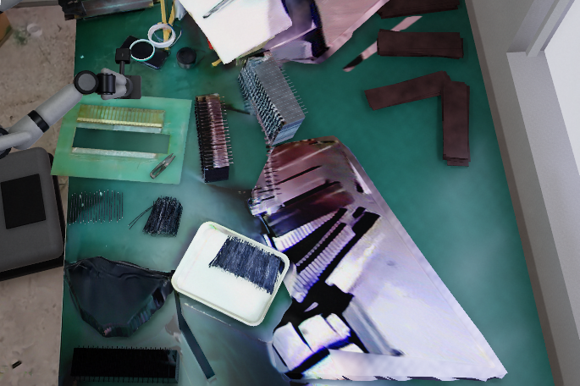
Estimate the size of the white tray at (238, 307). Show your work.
True size: about 28.4 cm
Edges: (186, 251), (275, 294)
Size in pixels = sqrt((275 - 186)^2 + (294 - 251)^2) = 99 px
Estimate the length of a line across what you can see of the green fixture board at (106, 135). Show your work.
True size: about 39.8 cm
Edges: (59, 132), (186, 142)
Size in pixels = sqrt((186 - 59)^2 + (142 - 132)^2) = 127 px
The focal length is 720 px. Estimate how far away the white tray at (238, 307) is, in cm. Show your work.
Depth = focal length * true size / size in pixels = 720 * 28.4 / 99 = 206.5 cm
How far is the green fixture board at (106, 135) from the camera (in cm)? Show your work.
Depth = focal length * true size / size in pixels = 720 * 39.8 / 127 = 225.6 cm
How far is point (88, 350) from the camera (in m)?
1.89
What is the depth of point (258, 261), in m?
2.06
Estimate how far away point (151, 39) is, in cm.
237.5
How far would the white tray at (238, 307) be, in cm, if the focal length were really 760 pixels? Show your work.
Depth = focal length * true size / size in pixels = 760 * 28.4 / 99 = 218.0 cm
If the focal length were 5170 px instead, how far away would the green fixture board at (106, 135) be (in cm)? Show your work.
Depth = focal length * true size / size in pixels = 5170 * 39.8 / 127 = 1620.2 cm
